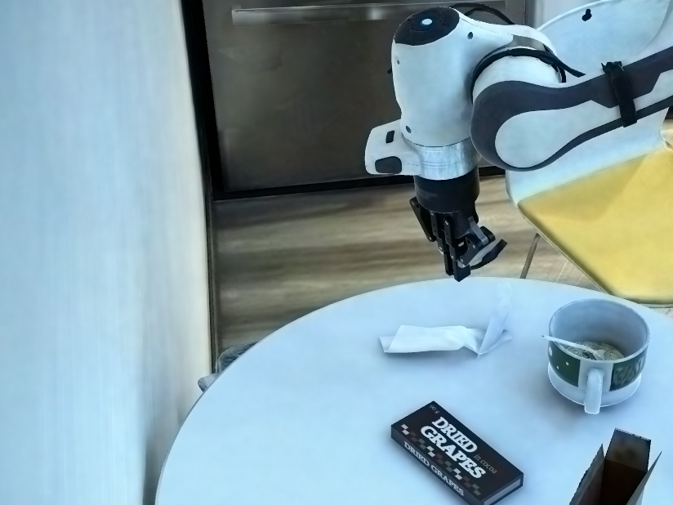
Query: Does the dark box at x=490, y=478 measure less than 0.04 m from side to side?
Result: no
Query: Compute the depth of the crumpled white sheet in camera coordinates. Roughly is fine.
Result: 1.6 m
